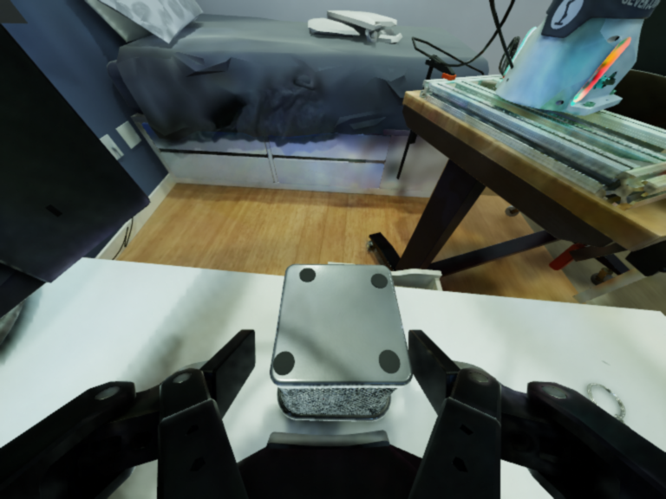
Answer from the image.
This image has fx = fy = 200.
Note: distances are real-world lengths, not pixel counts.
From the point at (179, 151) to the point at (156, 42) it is 55.3 cm.
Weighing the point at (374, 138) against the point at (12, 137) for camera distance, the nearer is the point at (12, 137).
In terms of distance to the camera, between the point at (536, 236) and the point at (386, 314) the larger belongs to the point at (536, 236).
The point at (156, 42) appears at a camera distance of 111.4 cm.
